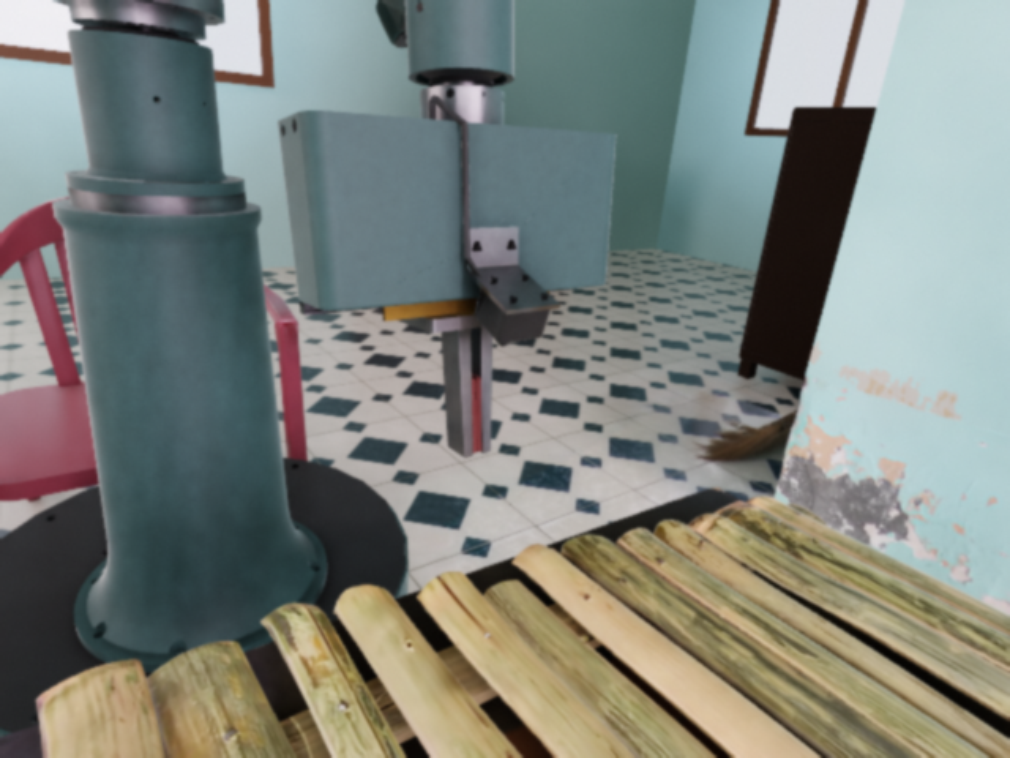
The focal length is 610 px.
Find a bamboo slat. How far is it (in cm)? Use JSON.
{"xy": [368, 610], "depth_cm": 29.5}
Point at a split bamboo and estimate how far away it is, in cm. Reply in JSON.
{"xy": [758, 637], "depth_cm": 30.4}
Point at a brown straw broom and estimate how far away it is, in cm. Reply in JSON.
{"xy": [731, 442], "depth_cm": 171.1}
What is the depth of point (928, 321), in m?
0.926
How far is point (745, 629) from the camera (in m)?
0.309
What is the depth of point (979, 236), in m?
0.859
